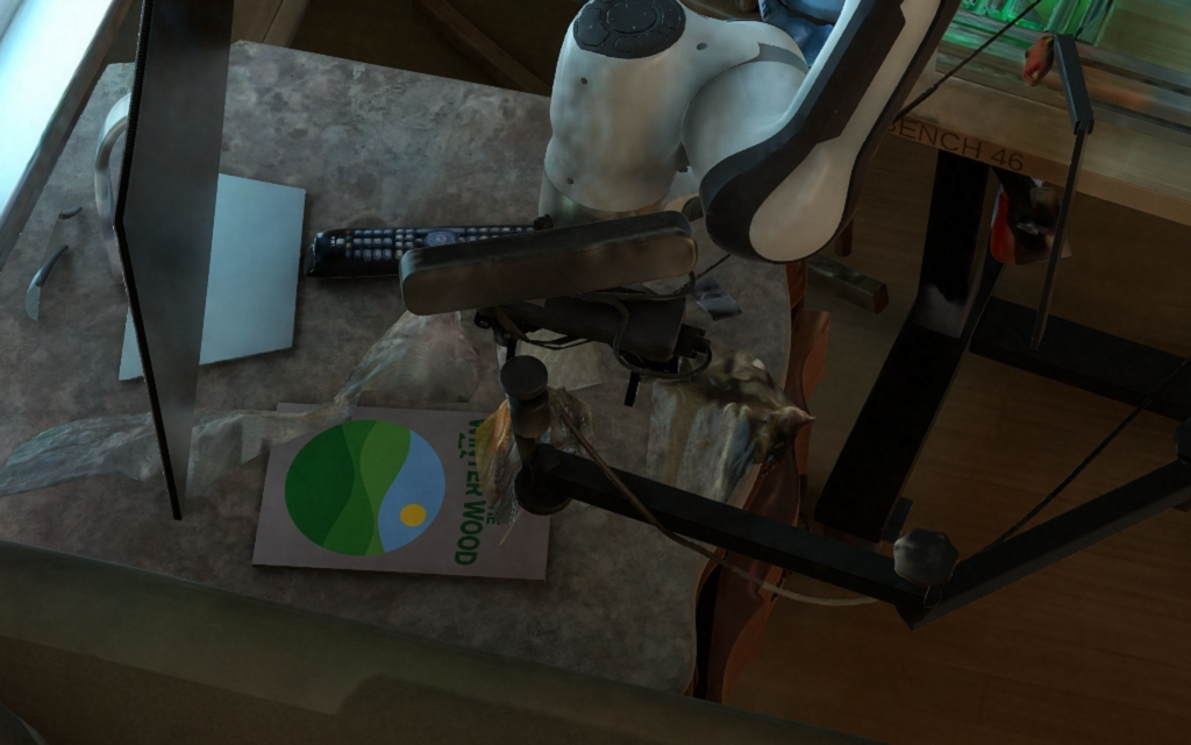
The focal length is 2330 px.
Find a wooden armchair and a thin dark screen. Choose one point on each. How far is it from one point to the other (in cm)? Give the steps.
Wooden armchair: at (486, 51), depth ~ 281.1 cm
Thin dark screen: at (176, 205), depth ~ 165.4 cm
Gap in the image plane ~ 31.6 cm
Depth gap = 281.1 - 165.4 = 115.7 cm
Distance = sqrt(gap in the image plane**2 + depth gap**2) = sqrt(31.6**2 + 115.7**2) = 119.9 cm
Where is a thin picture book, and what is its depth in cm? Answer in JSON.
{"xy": [349, 509], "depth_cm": 183.2}
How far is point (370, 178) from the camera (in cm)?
203.4
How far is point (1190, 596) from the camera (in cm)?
240.4
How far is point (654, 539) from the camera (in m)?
1.819
